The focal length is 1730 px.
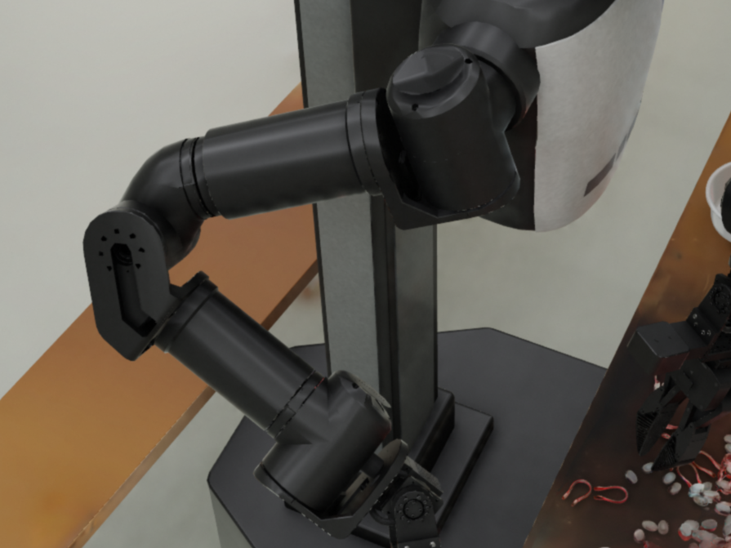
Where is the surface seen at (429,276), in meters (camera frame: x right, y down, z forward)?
(0.080, 0.003, 2.167)

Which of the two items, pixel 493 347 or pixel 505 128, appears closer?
pixel 505 128

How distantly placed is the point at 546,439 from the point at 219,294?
1.000 meters

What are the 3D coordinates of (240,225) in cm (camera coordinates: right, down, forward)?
(-18.7, -7.2, 259.1)

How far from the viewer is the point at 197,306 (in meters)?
1.584

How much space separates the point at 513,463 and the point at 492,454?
33 mm

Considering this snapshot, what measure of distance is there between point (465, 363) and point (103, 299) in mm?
1110

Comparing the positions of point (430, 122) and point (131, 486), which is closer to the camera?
point (430, 122)

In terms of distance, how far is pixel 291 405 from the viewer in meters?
1.581

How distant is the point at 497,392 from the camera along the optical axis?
2557mm

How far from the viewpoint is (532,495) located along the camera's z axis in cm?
244.5

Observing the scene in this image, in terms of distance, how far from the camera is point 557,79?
1554 millimetres

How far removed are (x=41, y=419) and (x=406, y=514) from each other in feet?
3.058

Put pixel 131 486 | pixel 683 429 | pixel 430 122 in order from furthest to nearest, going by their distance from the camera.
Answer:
1. pixel 131 486
2. pixel 683 429
3. pixel 430 122

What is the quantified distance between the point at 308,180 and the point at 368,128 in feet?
0.243

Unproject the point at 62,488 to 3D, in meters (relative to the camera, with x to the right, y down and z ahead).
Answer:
(-0.406, 0.288, 2.310)

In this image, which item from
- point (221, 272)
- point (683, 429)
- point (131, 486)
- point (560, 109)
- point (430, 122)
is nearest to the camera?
point (430, 122)

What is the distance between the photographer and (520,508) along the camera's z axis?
2.432 meters

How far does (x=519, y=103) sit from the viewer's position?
5.012 ft

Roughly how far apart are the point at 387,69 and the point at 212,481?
942 mm

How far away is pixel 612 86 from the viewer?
1614mm

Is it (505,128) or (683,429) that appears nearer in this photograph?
(505,128)

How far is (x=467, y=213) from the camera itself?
153.1 centimetres
